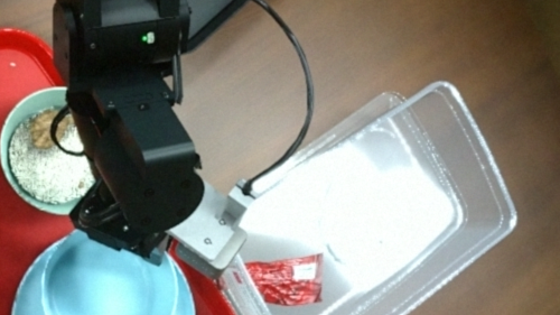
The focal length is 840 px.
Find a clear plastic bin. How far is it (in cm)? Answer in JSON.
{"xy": [417, 177], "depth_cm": 98.9}
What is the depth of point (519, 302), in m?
1.049
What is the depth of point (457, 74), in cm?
103.2
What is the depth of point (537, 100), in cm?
107.7
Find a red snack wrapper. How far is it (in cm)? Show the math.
Position in the image: (274, 285)
Edges: (284, 260), (289, 305)
Size in pixels = sqrt((289 - 284)^2 + (305 - 260)^2) = 45 px
Physical size: about 5.0 cm
Depth = focal length * physical size / size in pixels = 840 * 5.0 / 45 = 93.3 cm
